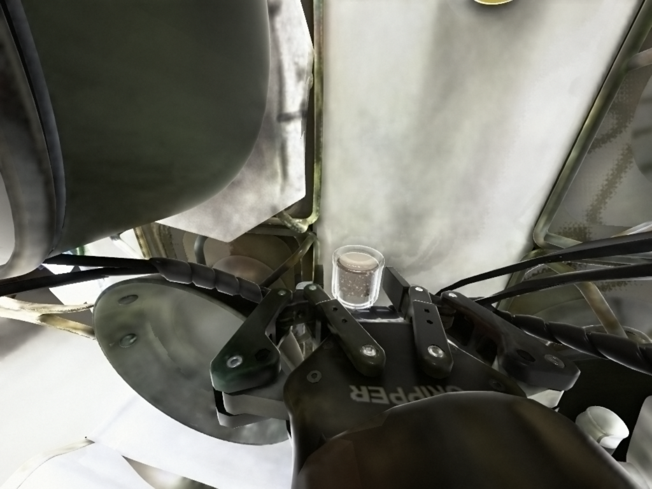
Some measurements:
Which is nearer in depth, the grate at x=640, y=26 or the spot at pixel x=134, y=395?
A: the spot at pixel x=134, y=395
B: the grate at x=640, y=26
B
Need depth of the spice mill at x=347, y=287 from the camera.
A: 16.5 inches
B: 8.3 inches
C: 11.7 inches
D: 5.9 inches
D
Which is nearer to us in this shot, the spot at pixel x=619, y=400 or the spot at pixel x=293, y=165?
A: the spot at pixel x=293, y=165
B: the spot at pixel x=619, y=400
A
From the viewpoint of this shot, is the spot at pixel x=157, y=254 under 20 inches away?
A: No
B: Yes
B
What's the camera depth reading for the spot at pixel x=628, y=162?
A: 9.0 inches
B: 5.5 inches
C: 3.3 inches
B
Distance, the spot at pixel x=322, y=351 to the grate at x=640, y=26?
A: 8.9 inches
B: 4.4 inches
A
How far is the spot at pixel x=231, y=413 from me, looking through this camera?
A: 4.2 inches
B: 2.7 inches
B
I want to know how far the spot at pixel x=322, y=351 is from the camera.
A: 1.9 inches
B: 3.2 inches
B
